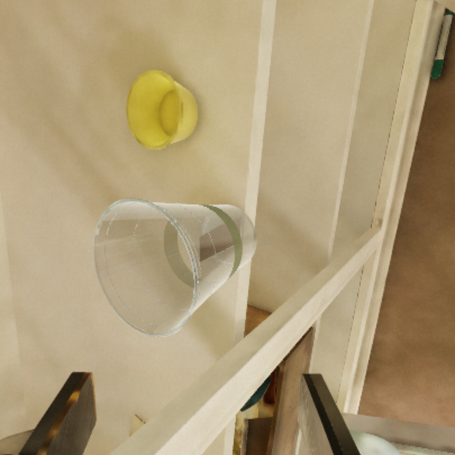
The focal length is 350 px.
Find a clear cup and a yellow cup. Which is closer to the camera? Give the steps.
Clear cup: pixel (153, 288), depth ~ 27.0 cm
Yellow cup: pixel (170, 107), depth ~ 30.7 cm
Comparison: 27.0 < 30.7
Closer: clear cup
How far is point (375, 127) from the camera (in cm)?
75.9
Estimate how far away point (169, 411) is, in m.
0.238
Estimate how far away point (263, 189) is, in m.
0.591
